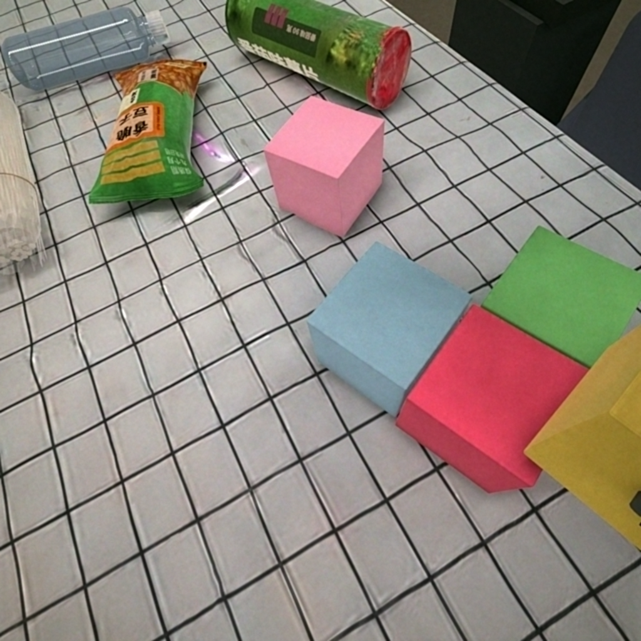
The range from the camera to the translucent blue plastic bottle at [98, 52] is 0.453 m.
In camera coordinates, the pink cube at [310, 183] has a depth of 0.308 m.
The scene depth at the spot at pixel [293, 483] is 0.259 m.
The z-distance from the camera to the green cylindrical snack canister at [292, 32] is 0.398 m.
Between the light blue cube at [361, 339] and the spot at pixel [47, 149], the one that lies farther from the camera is the spot at pixel [47, 149].
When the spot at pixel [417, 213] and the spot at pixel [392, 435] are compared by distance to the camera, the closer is the spot at pixel [392, 435].
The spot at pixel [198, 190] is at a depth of 0.387 m.
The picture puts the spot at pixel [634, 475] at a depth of 0.124 m.
